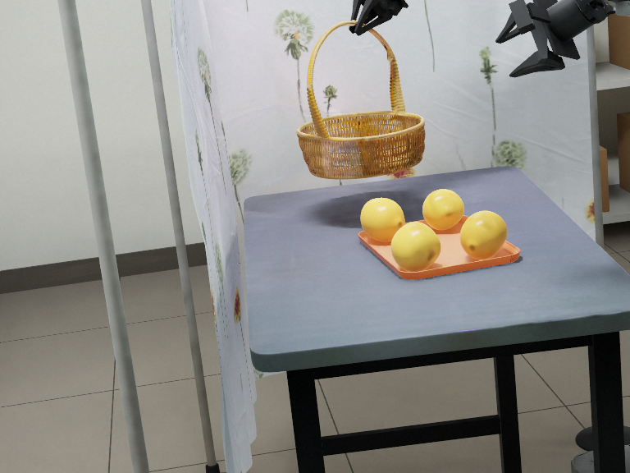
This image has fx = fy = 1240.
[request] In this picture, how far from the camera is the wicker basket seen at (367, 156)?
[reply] 2.30m.
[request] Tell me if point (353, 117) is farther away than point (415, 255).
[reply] Yes.
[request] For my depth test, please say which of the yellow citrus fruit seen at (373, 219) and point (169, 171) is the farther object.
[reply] Point (169, 171).
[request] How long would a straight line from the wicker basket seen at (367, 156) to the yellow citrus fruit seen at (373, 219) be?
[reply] 0.14m.
